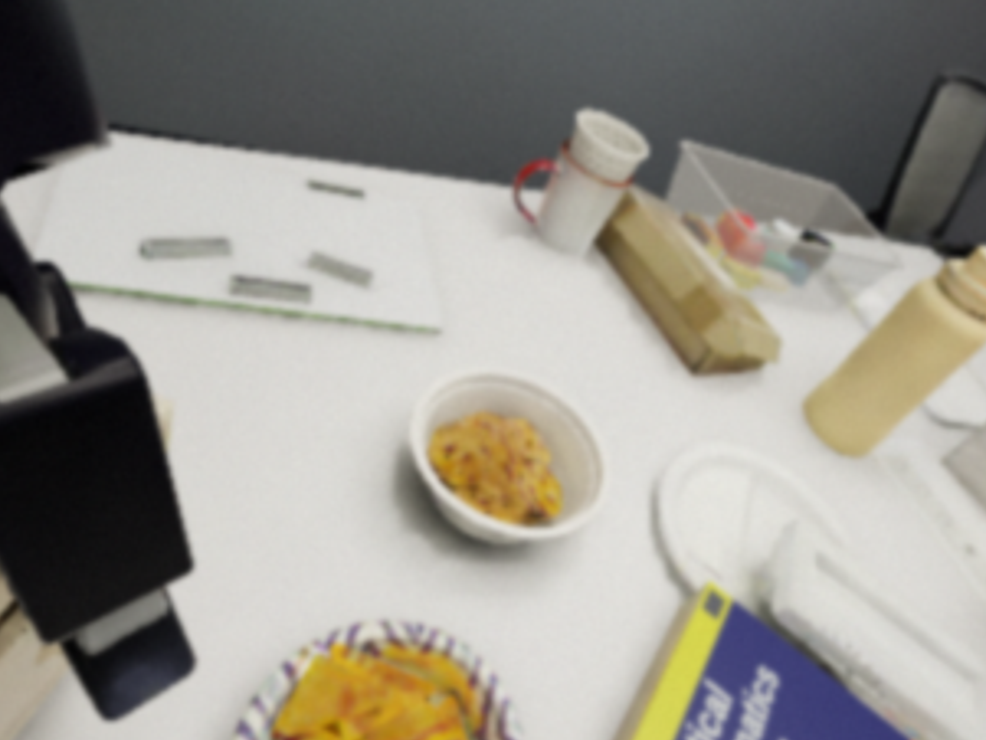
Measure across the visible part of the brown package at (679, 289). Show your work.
True size ≈ 24.4 cm
Opposite edges: (613, 209), (746, 369)
Size in the image = √((746 − 613)² + (369 − 209)²) = 208 px
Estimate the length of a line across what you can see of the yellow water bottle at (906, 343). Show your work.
True size ≈ 9.3 cm
Opposite edges: (881, 317), (946, 383)
Size in the image = √((946 − 881)² + (383 − 317)²) = 93 px
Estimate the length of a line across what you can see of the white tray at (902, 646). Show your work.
True size ≈ 21.7 cm
Opposite edges: (766, 557), (976, 722)
Size in the image = √((976 − 766)² + (722 − 557)²) = 267 px
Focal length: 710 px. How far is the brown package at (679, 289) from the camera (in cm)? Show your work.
Distance = focal length × true size ÷ size in the image = 710 × 24.4 ÷ 208 = 83.3 cm
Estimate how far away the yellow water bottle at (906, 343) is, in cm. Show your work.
Distance = focal length × true size ÷ size in the image = 710 × 9.3 ÷ 93 = 71.0 cm
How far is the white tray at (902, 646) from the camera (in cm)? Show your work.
Distance = focal length × true size ÷ size in the image = 710 × 21.7 ÷ 267 = 57.7 cm
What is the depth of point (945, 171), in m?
1.80
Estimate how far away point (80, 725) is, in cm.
34.3
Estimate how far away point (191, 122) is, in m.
1.74
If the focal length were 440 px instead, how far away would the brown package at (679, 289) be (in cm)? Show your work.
Distance = focal length × true size ÷ size in the image = 440 × 24.4 ÷ 208 = 51.6 cm
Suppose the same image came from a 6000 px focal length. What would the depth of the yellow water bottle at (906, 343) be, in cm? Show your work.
Distance = focal length × true size ÷ size in the image = 6000 × 9.3 ÷ 93 = 600.0 cm
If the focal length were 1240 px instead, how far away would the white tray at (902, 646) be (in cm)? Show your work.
Distance = focal length × true size ÷ size in the image = 1240 × 21.7 ÷ 267 = 100.8 cm
